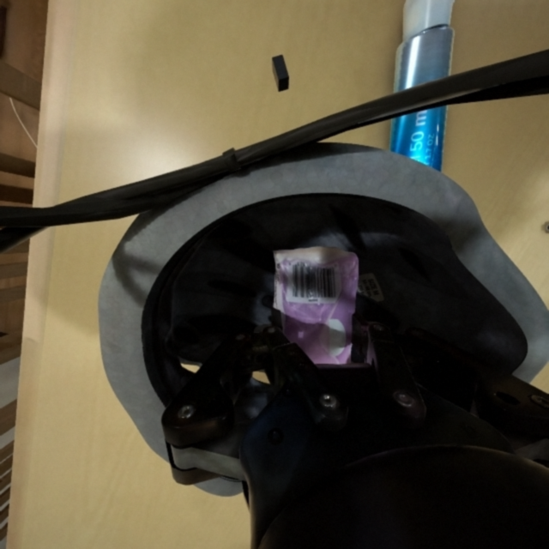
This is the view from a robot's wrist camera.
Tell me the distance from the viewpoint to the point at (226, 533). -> Roughly 323 mm from the viewpoint.
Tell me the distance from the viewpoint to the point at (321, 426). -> Roughly 62 mm from the viewpoint.
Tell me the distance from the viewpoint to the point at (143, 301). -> Roughly 84 mm from the viewpoint.
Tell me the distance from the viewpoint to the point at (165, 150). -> Roughly 181 mm from the viewpoint.
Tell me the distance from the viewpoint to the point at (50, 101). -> Roughly 169 mm from the viewpoint.
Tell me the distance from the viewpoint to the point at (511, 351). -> Roughly 117 mm from the viewpoint.
